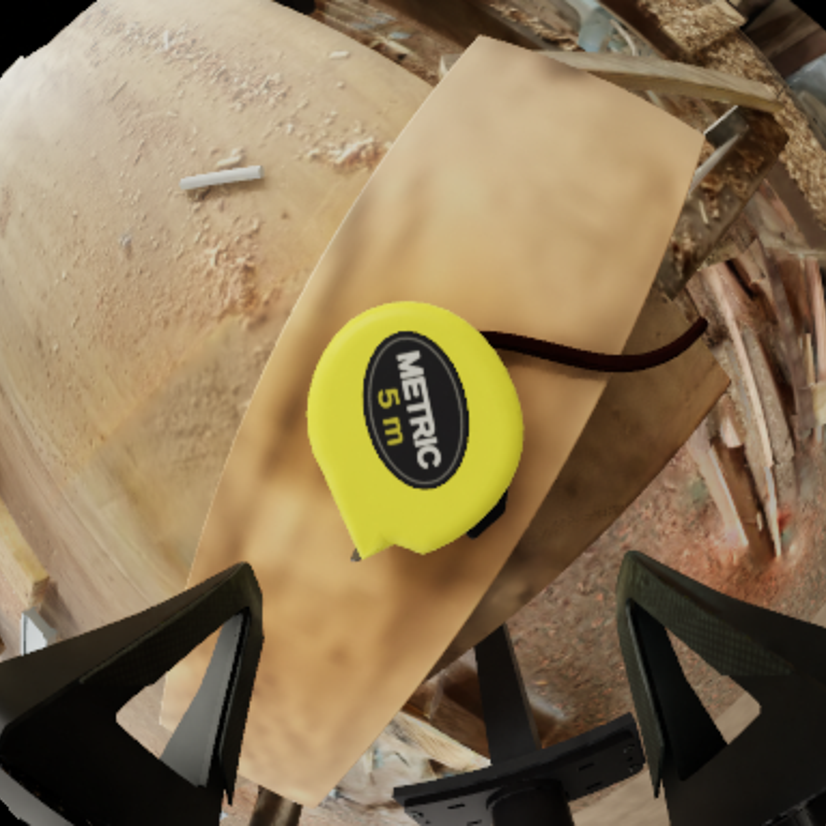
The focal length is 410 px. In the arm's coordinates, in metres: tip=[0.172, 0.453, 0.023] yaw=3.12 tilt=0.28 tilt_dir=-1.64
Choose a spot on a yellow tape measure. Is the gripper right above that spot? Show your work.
Yellow tape measure: pixel (424, 390)
Spot straight below the gripper: (433, 528)
Gap right in the image ≈ -0.001 m
Gap up in the image ≈ 0.047 m
Image right, in the arm's axes = (cos(yaw), sin(yaw)) = (cos(3.12), sin(3.12)) = (-1.000, 0.022)
Image up, in the arm's axes = (-sin(yaw), cos(yaw)) = (-0.022, -1.000)
Move = gap right × image right + gap up × image up = -0.001 × (-1.000, 0.022) + 0.047 × (-0.022, -1.000) = (0.000, -0.047) m
New position = tip + move = (0.172, 0.453) + (0.000, -0.047) = (0.172, 0.406) m
Distance to move = √(0.000² + (-0.047)²) = 0.047 m
Lined up (within 0.02 m)? 0.047 ≥ 0.02, so no
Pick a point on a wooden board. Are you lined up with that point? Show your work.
Wooden board: pixel (629, 67)
Spot straight below the gripper: (433, 528)
Gap right in the image ≈ 0.159 m
Gap up in the image ≈ 0.291 m
Image right, in the arm's axes = (cos(yaw), sin(yaw)) = (cos(3.12), sin(3.12)) = (-1.000, 0.022)
Image up, in the arm's axes = (-sin(yaw), cos(yaw)) = (-0.022, -1.000)
Move = gap right × image right + gap up × image up = 0.159 × (-1.000, 0.022) + 0.291 × (-0.022, -1.000) = (-0.165, -0.288) m
New position = tip + move = (0.172, 0.453) + (-0.165, -0.288) = (0.007, 0.165) m
Distance to move = √((-0.165)² + (-0.288)²) = 0.332 m
Lined up (within 0.02 m)? 0.332 ≥ 0.02, so no
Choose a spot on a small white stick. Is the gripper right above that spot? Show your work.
Small white stick: pixel (257, 168)
Spot straight below the gripper: (433, 528)
Gap right in the image ≈ -0.100 m
Gap up in the image ≈ 0.183 m
Image right, in the arm's axes = (cos(yaw), sin(yaw)) = (cos(3.12), sin(3.12)) = (-1.000, 0.022)
Image up, in the arm's axes = (-sin(yaw), cos(yaw)) = (-0.022, -1.000)
Move = gap right × image right + gap up × image up = -0.100 × (-1.000, 0.022) + 0.183 × (-0.022, -1.000) = (0.096, -0.185) m
New position = tip + move = (0.172, 0.453) + (0.096, -0.185) = (0.268, 0.268) m
Distance to move = √(0.096² + (-0.185)²) = 0.208 m
Lined up (within 0.02 m)? 0.208 ≥ 0.02, so no
